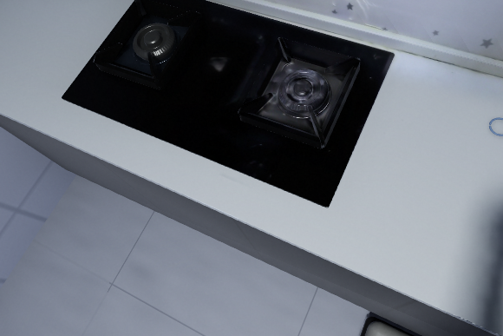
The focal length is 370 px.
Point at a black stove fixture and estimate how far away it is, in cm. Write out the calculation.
Position in the image: (342, 67)
Edges: (260, 72), (342, 108)
Size in the image = √((342 - 260)² + (108 - 72)²) = 90 px
Real size ≈ 21.8 cm
Distance from the camera = focal length · real size / size in the image = 370 · 21.8 / 90 = 89.6 cm
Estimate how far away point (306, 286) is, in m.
1.45
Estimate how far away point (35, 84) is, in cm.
101.4
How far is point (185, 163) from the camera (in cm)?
85.9
